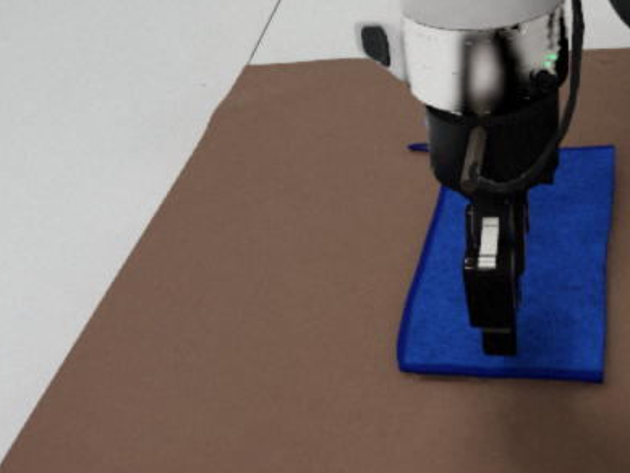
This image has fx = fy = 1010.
> What depth does the camera see point (217,397) at? Round it. Reply in plain English.
That's 70 cm.
> the depth at point (282,255)? Round it. Reply in plain English.
Depth: 83 cm.
> How far is it from point (131,287) over to point (217,397)? Round it. Reply in plain English.
Roughly 17 cm in a straight line.
> In terms of distance to the camera, which is greater: point (332,144) or point (209,379)? Reply in plain English.
That would be point (332,144).
> Depth estimate for point (131,287), please. Round it. Reply in plain English.
About 83 cm.
> Along the viewing direction, how far away is point (225,268)? Round it. Reply in plain English.
Estimated at 83 cm.
> How far would I have to move to get from point (209,379) to point (225,268) in a straight line? Round it. Reply in plain English.
Around 13 cm.
